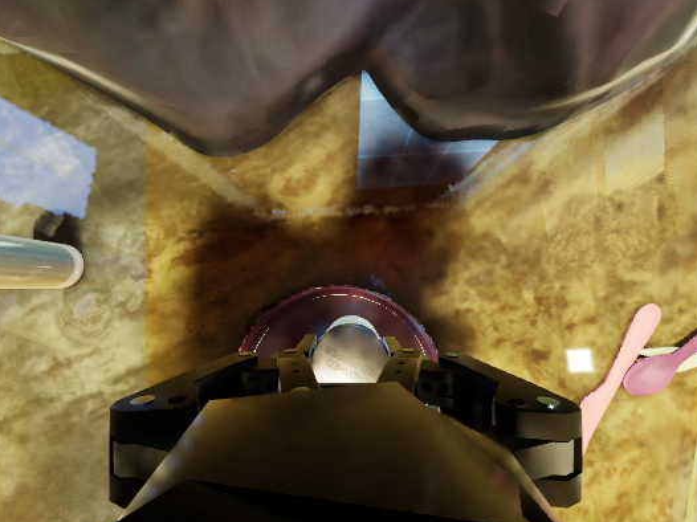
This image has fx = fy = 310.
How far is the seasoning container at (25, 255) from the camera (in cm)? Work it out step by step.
Real span ≈ 4.2 cm
Edge pixels: (21, 237), (21, 288)
Span in the image = 288 - 237 = 51 px
Distance from the camera = focal length × real span / span in the image = 310 × 4.2 / 51 = 25.5 cm
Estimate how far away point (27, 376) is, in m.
0.288
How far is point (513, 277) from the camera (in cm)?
29.9
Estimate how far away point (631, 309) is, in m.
0.297
